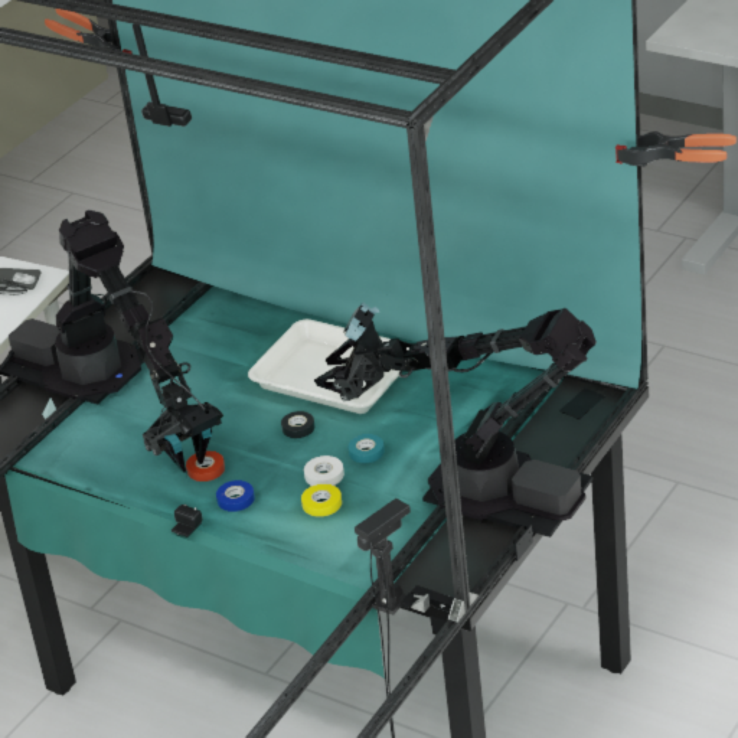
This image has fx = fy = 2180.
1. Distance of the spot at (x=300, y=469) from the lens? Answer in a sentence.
The camera is separated from the spot at (x=300, y=469) by 427 centimeters.
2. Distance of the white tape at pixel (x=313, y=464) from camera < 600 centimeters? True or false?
true
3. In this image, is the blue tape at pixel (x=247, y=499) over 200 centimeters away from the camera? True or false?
true
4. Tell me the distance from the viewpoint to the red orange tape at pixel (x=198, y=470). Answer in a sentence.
Looking through the camera, the red orange tape at pixel (x=198, y=470) is about 427 centimeters away.
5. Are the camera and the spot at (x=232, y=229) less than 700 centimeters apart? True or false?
true
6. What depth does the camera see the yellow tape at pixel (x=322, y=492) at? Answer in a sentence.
The distance from the camera to the yellow tape at pixel (x=322, y=492) comes out to 418 centimeters.
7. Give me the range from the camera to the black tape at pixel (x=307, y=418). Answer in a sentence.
In this image, the depth of the black tape at pixel (x=307, y=418) is roughly 437 centimeters.
